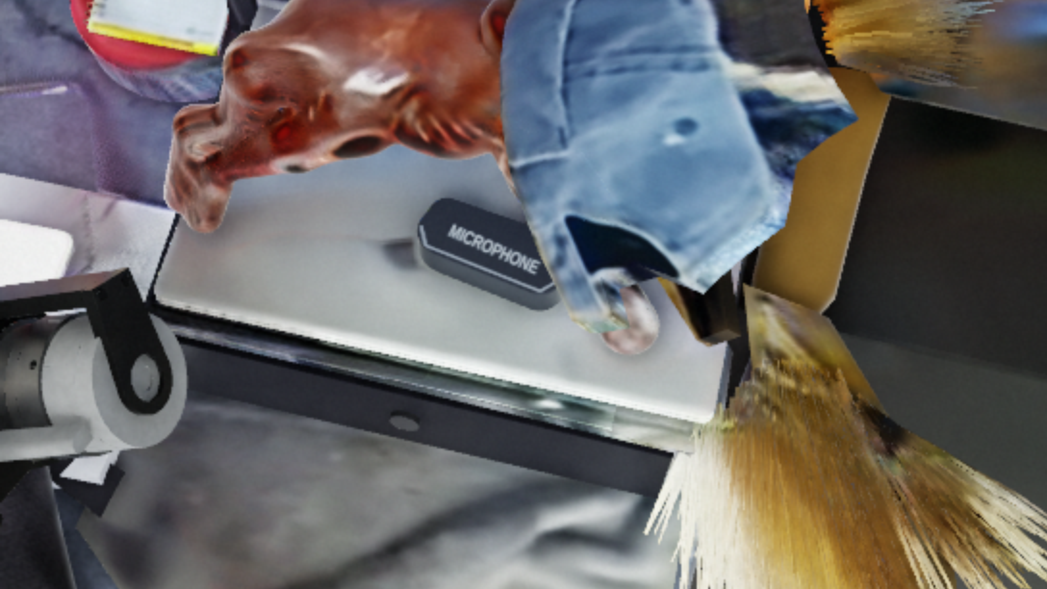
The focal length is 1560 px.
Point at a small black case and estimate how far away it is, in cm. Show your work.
Pixel: (493, 258)
Edges: (479, 288), (507, 217)
Size in the image = sqrt((507 - 479)**2 + (288 - 217)**2) = 76 px
Physical size ~ 4.3 cm
Distance from the camera = focal length * physical size / size in the image = 1560 * 4.3 / 76 = 88.3 cm
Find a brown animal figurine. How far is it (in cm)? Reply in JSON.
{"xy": [339, 68], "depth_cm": 78.2}
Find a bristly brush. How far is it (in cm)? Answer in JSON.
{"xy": [867, 484], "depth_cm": 87.7}
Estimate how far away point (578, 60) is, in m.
0.715
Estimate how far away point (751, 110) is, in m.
0.707
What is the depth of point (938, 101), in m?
1.010
